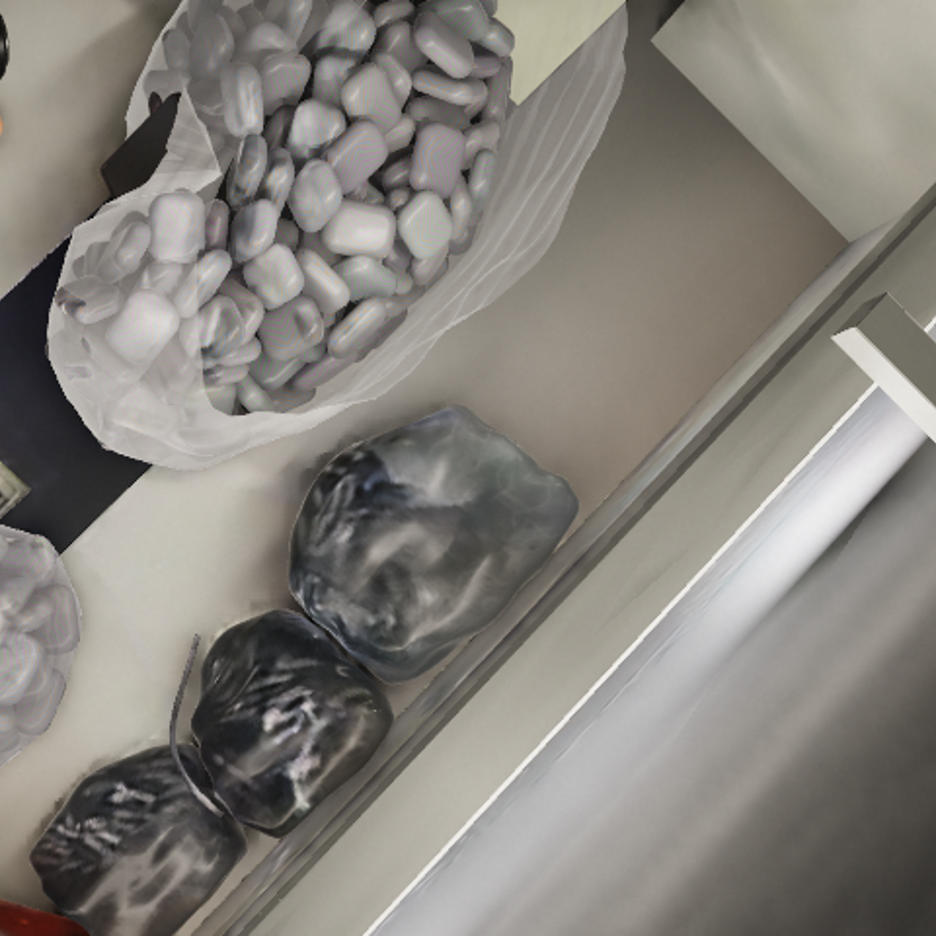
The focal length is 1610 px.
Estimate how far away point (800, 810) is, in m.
0.60
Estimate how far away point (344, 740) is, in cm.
129.5
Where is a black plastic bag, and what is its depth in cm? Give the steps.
Pixel: (184, 829)
Endpoints: (69, 918), (333, 645)
Apparent span = √((333 - 69)² + (918 - 645)²) = 380 px
True span ≈ 30.6 cm
Distance from the camera = focal length · true span / apparent span = 1610 · 30.6 / 380 = 129.6 cm
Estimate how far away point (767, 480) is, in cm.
74.2
